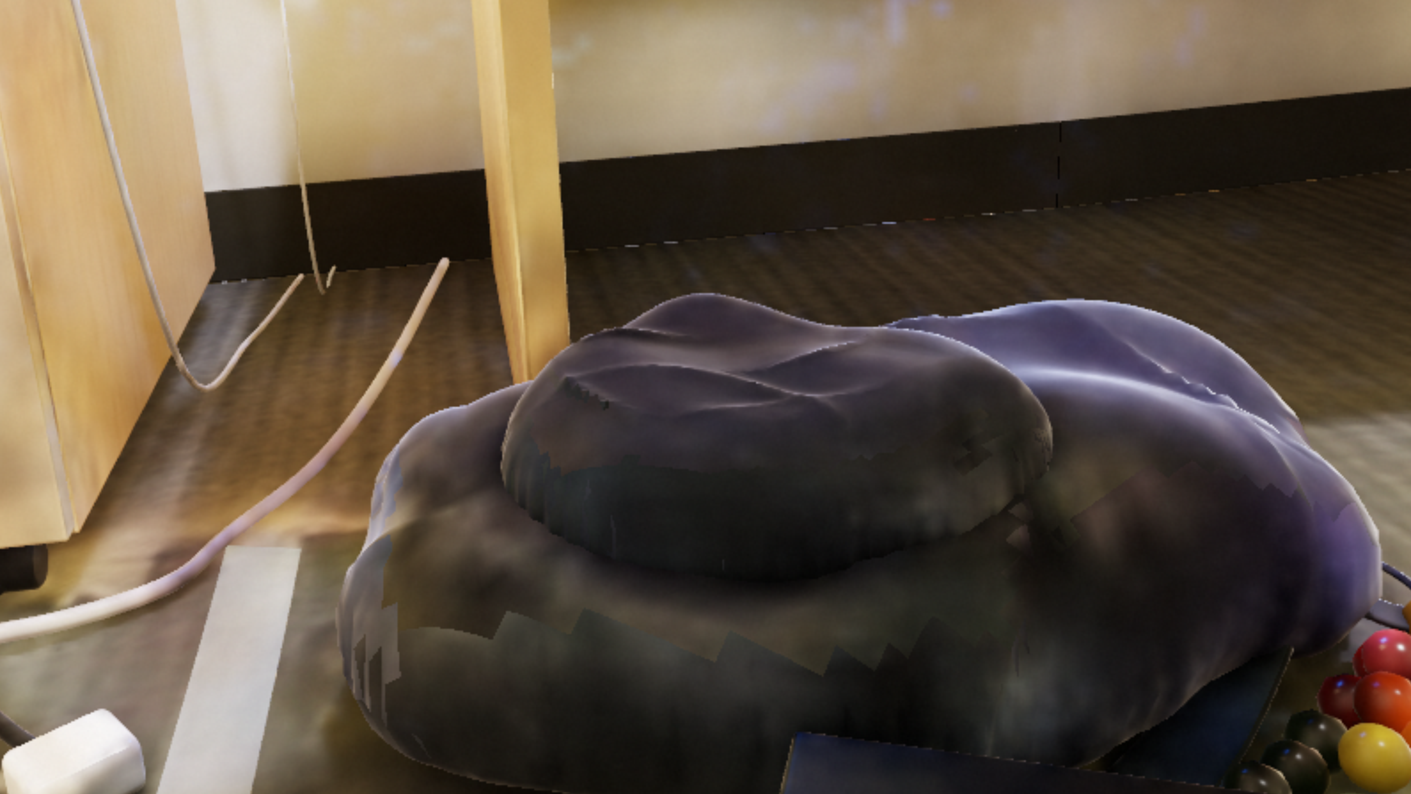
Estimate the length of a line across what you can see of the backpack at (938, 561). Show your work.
Physical size ≈ 47.7 cm
Edges: (362, 551), (1398, 570)
Size in the image = sqrt((1398 - 362)^2 + (570 - 551)^2) = 1036 px
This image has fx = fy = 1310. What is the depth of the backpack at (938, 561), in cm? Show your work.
Depth = focal length * physical size / size in the image = 1310 * 47.7 / 1036 = 60.3 cm
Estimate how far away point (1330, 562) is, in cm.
59.6
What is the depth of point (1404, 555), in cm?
75.7
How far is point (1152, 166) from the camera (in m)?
1.505
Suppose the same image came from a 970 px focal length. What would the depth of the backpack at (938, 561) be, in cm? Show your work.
Depth = focal length * physical size / size in the image = 970 * 47.7 / 1036 = 44.7 cm
